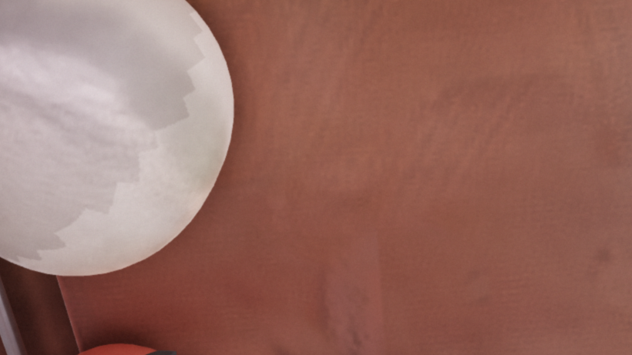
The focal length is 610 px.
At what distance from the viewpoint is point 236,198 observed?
20.0 centimetres

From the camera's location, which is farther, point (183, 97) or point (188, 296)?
point (188, 296)

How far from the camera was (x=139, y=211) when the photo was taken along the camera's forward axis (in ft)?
0.47

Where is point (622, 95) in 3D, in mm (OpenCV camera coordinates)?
(91, -24, 178)

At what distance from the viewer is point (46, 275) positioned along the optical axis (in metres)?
0.25

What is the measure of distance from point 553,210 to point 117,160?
13.5cm

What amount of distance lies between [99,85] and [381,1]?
0.271ft

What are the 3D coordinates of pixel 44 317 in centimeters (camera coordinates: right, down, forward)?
(-11.2, 5.8, 25.4)

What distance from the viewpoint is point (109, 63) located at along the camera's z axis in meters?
0.13

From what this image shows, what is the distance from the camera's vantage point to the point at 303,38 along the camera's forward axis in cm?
17.7

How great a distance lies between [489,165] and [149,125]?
4.17 inches

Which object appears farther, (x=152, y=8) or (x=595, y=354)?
(x=595, y=354)

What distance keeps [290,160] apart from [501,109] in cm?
6.6

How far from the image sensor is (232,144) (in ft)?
0.63

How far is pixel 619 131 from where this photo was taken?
183mm

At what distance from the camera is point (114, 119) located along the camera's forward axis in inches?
5.23

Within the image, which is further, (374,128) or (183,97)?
(374,128)
